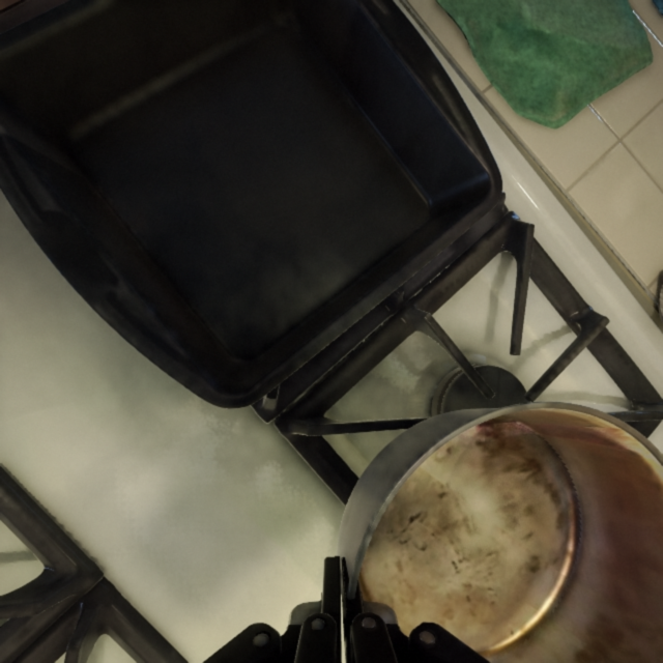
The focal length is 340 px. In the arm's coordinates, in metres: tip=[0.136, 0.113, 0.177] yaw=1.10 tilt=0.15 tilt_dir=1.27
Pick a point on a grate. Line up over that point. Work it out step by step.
Grate: at (548, 279)
Where the gripper would land: (318, 497)
Offset right in the image ≈ 0.197 m
Offset up in the image ≈ 0.171 m
Image right, in the arm's axes = (cos(yaw), sin(yaw)) = (cos(1.10), sin(1.10)) = (0.454, 0.891)
Image up, in the arm's axes = (-sin(yaw), cos(yaw)) = (-0.891, 0.454)
Move = offset right × image right + offset up × image up = 0.197 × (0.454, 0.891) + 0.171 × (-0.891, 0.454) = (-0.063, 0.253) m
Target = tip + move = (0.136, 0.113) + (-0.063, 0.253) = (0.073, 0.366) m
Length of the move = √((-0.063)² + 0.253²) = 0.261 m
Lined up before moving (within 0.02 m)? 0.261 ≥ 0.02, so no
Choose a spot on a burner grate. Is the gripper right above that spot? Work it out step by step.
Burner grate: at (17, 512)
Where the gripper would land: (318, 497)
Offset right in the image ≈ -0.189 m
Offset up in the image ≈ 0.007 m (as if seen from straight overhead; perspective puts the point's pixel below the landing spot)
Image right, in the arm's axes = (cos(yaw), sin(yaw)) = (cos(1.10), sin(1.10)) = (0.454, 0.891)
Image up, in the arm's axes = (-sin(yaw), cos(yaw)) = (-0.891, 0.454)
Move = offset right × image right + offset up × image up = -0.189 × (0.454, 0.891) + 0.007 × (-0.891, 0.454) = (-0.092, -0.165) m
Target = tip + move = (0.136, 0.113) + (-0.092, -0.165) = (0.044, -0.052) m
Length of the move = √((-0.092)² + (-0.165)²) = 0.189 m
Lined up (within 0.02 m)? 0.189 ≥ 0.02, so no
